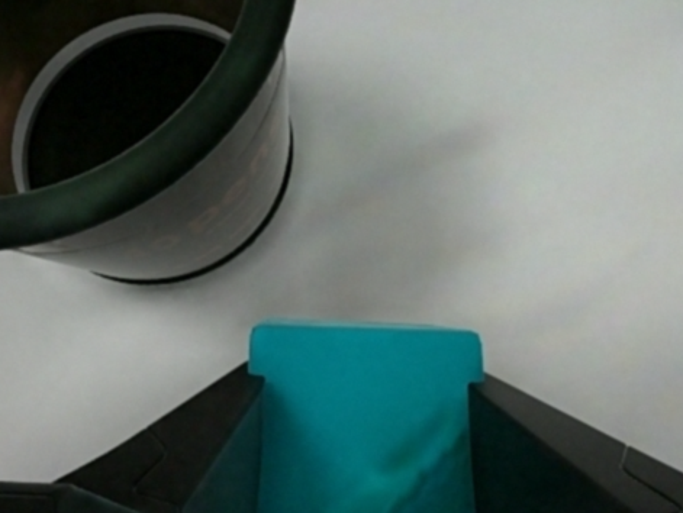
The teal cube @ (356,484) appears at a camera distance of 9.5 centimeters.
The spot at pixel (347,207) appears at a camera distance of 18.0 centimeters.
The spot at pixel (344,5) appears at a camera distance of 18.9 centimeters.
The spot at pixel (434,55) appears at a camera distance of 18.8 centimeters.
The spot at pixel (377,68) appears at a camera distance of 18.6 centimeters.
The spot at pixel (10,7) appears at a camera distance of 14.0 centimeters.
